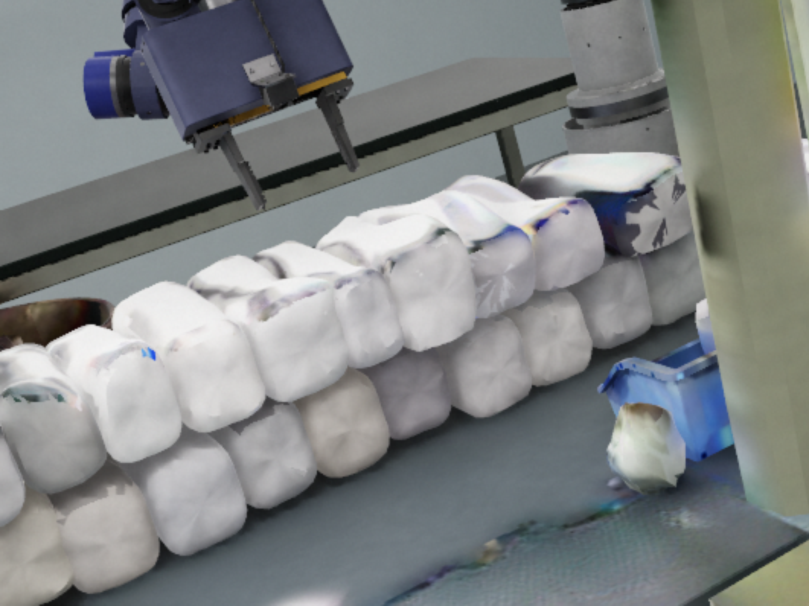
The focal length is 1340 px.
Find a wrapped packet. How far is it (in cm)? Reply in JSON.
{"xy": [278, 326], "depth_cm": 92.6}
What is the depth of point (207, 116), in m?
1.060
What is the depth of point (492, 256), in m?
0.989
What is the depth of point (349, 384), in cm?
96.7
